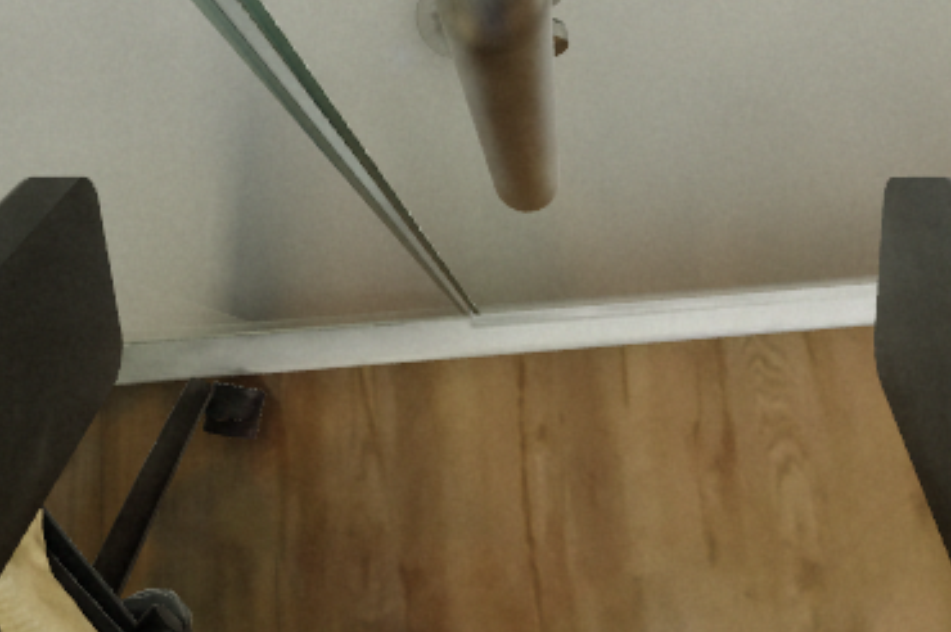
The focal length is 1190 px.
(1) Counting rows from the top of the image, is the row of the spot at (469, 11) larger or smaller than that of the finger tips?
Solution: smaller
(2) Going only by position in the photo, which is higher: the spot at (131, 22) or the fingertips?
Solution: the spot at (131, 22)
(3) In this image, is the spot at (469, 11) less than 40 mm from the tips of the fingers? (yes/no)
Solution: no
